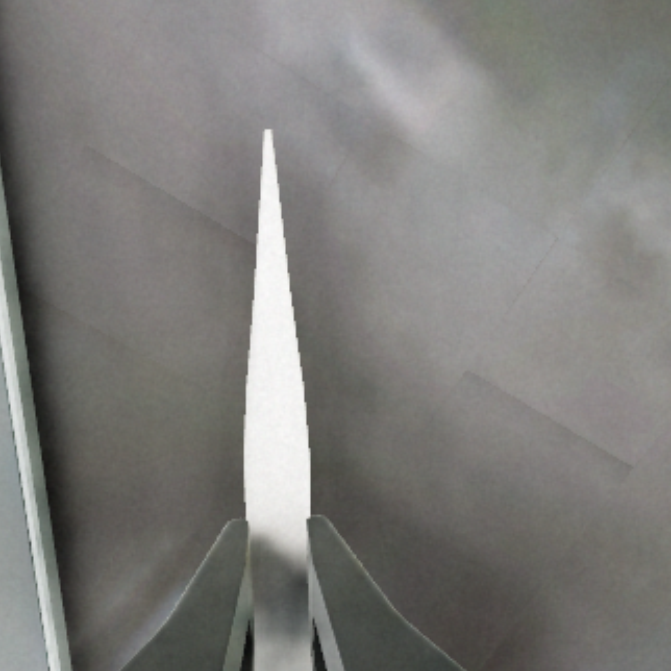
1. Find out if the tweezers at pixel (265,459) is farther than 20 centimetres from the camera
Answer yes or no.
No.
2. What's the camera depth reading for point (136,324) (centimetres)? No need to be exact.
14
3. I need to know which of point (94,661) and point (157,5) is farther from the camera.
point (94,661)
4. Is point (603,284) less than 8 centimetres away from where the picture was taken? Answer yes or no.
No.
5. Looking at this photo, what's the depth of point (572,167) (centimetres)? No need to be exact.
14
6. Estimate the distance from the camera to point (565,107). (in centimetres) No need to be exact.
14
7. From this vantage point, how far off is point (113,28) (centimetres)? No need to be exact.
13
